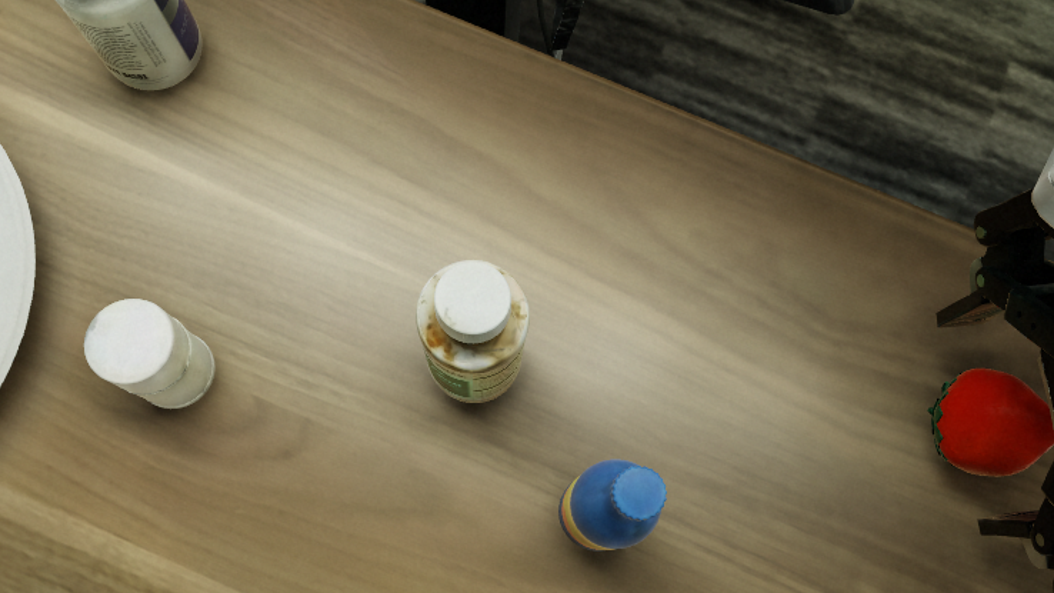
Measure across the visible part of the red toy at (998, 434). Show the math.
Actual size ≈ 4.7 cm
Edges: (945, 381), (1029, 465)
Size in the image = √((1029 - 945)² + (465 - 381)²) = 119 px
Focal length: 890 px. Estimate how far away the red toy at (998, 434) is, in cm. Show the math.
Distance = focal length · actual size / size in the image = 890 · 4.7 / 119 = 35.2 cm
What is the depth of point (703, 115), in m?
1.610
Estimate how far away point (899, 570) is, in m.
0.384
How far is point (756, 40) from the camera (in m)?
1.650
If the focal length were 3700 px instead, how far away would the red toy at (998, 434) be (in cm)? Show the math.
Distance = focal length · actual size / size in the image = 3700 · 4.7 / 119 = 146.1 cm
